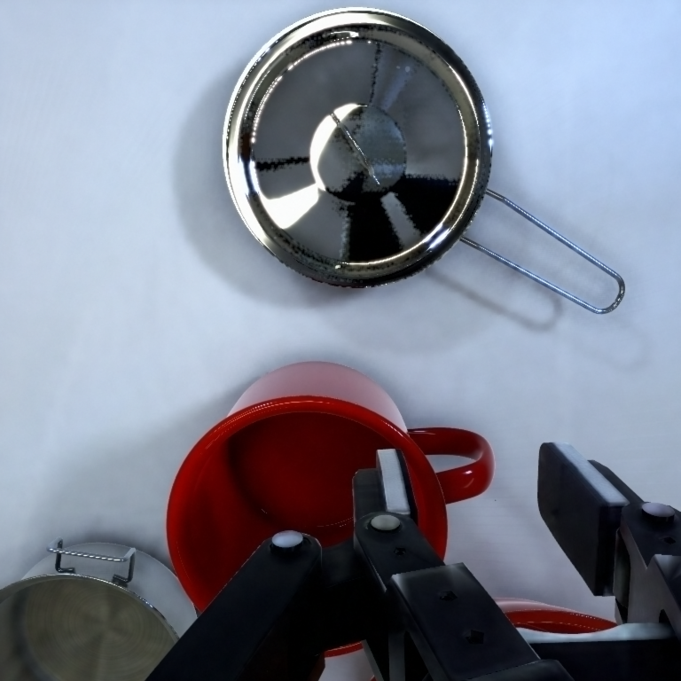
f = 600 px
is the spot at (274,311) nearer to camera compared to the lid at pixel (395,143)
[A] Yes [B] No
B
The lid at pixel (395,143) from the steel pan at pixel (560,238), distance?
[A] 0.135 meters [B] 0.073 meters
B
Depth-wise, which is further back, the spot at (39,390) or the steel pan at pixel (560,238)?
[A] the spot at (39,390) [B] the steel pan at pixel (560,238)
A
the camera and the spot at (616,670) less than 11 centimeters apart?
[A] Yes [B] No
A
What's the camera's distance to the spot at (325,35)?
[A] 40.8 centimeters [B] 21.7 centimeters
B
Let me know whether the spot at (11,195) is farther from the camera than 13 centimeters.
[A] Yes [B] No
A
